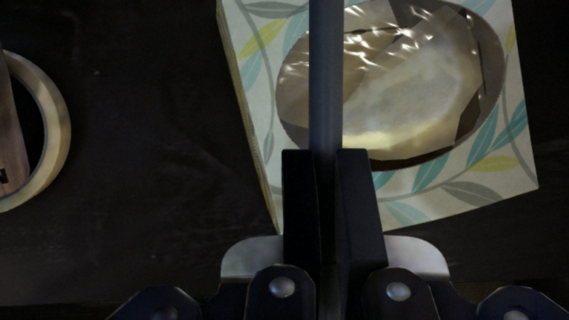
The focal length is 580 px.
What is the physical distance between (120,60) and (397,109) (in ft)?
0.578

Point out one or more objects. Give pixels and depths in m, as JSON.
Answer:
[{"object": "tape roll", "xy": [52, 120], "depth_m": 0.317}]

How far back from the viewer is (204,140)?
0.353 m

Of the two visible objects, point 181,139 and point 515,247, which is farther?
point 515,247

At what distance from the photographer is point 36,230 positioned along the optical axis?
13.67 inches

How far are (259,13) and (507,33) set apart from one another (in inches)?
3.93

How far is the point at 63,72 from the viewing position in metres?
0.337

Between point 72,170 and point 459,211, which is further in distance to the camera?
point 72,170

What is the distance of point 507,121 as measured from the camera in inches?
9.36

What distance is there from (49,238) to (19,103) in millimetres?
82

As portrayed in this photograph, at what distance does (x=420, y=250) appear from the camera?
0.112 metres

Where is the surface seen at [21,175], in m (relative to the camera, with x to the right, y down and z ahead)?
(-0.142, 0.009, 0.312)

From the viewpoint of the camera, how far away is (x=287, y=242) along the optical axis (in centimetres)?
11.0

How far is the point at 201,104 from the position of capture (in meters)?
0.350

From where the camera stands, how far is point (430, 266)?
0.109 metres

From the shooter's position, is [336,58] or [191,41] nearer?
[336,58]

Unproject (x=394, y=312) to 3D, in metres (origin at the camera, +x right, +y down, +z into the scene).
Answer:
(0.018, 0.025, 0.095)

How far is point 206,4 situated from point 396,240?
0.262 meters
